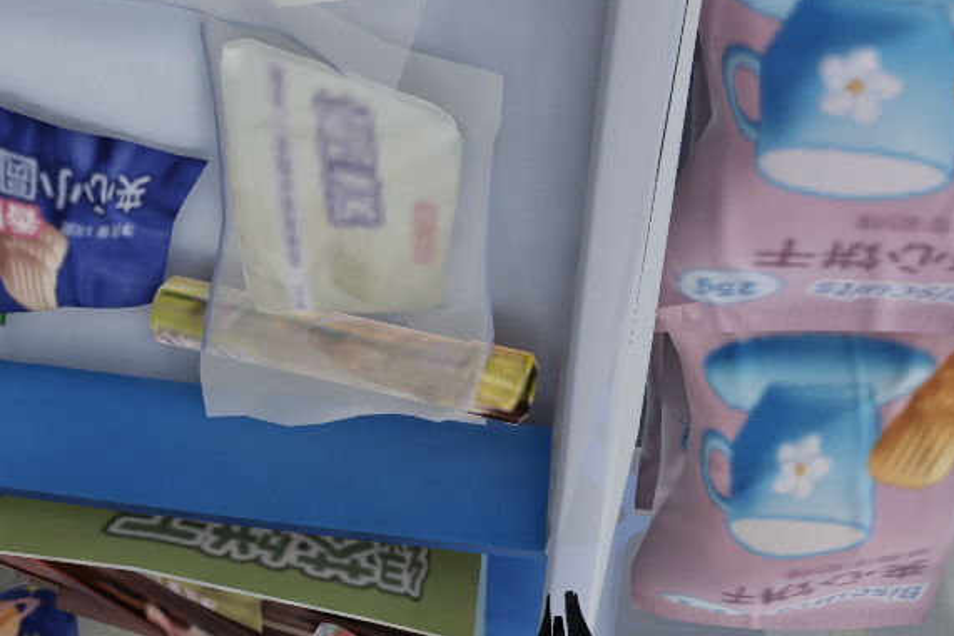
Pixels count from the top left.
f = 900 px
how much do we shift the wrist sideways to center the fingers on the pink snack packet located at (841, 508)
66 mm right

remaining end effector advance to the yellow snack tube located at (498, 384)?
151 mm

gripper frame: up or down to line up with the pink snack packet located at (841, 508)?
down

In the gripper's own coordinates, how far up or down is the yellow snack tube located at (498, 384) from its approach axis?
34 mm down

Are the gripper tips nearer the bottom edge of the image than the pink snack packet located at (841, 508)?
yes

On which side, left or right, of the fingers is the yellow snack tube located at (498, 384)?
left

